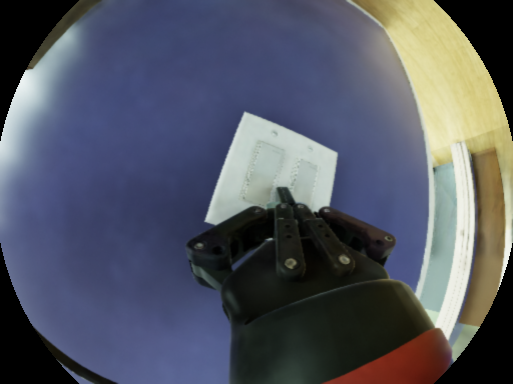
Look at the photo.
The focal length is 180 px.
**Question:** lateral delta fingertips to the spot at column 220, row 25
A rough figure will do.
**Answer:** 3 inches to the left

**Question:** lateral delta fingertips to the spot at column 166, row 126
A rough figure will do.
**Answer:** 5 inches to the left

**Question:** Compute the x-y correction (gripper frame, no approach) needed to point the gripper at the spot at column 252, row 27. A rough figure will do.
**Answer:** 1 inch to the left / 10 inches up

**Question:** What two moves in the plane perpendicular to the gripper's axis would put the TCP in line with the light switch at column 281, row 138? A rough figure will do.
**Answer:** 0 inches to the right / 2 inches up

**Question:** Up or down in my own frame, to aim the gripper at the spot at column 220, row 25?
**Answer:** up

